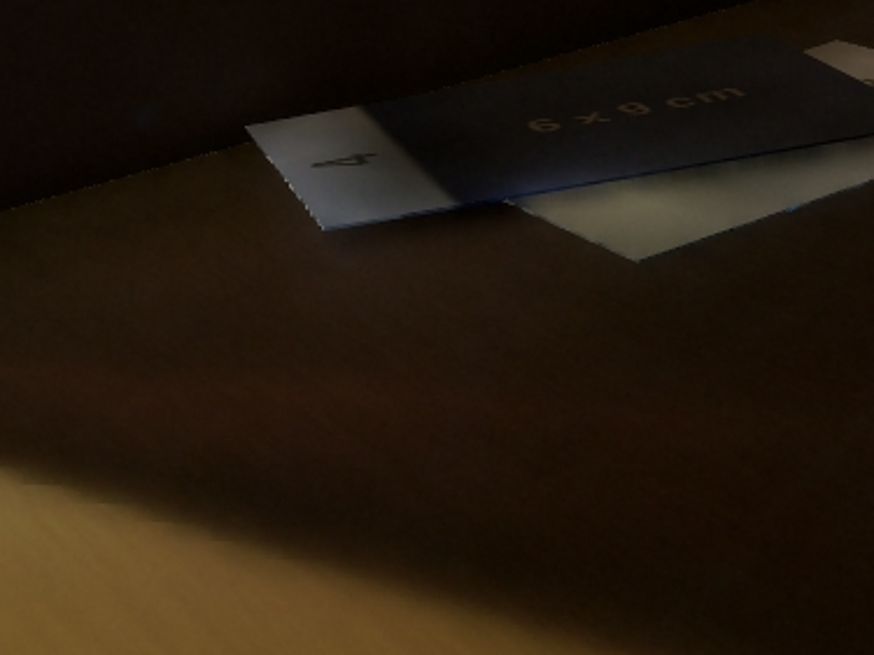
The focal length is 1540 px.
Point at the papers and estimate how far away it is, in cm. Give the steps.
Position in the image: (572, 136)
Edge pixels: (282, 177), (854, 77)
Span in the image = √((854 − 282)² + (177 − 77)²) = 581 px
True span ≈ 9.8 cm
Depth = focal length × true span ÷ span in the image = 1540 × 9.8 ÷ 581 = 26.0 cm
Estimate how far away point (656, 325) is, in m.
0.186
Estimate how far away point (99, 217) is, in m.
0.235
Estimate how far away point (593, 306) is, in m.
0.192
